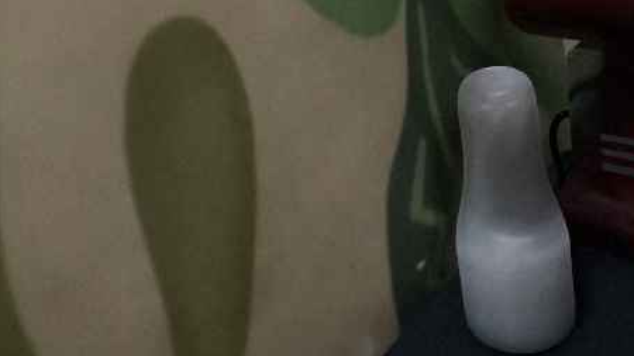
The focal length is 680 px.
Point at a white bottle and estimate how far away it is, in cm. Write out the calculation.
Location: (512, 308)
Endpoints: (456, 225), (563, 217)
Size in pixels = √((563 − 456)² + (225 − 217)²) = 107 px
Real size ≈ 5.9 cm
Distance from the camera = focal length × real size / size in pixels = 680 × 5.9 / 107 = 37.5 cm
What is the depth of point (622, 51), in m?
0.427
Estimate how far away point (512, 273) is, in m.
0.369
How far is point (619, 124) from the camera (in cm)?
43.4
